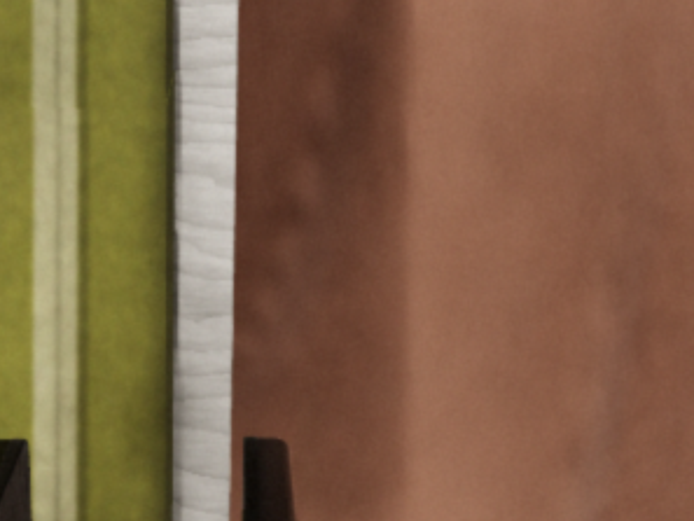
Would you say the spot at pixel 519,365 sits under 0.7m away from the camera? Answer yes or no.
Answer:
Yes.
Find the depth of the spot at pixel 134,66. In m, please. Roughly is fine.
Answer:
0.20
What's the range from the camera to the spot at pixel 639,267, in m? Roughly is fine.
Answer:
0.32
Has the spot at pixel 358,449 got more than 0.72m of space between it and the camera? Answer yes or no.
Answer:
No.
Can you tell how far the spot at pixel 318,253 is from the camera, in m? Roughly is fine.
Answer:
0.31
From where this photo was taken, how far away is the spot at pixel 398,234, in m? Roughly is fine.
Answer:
0.31
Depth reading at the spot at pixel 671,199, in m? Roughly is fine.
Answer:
0.32
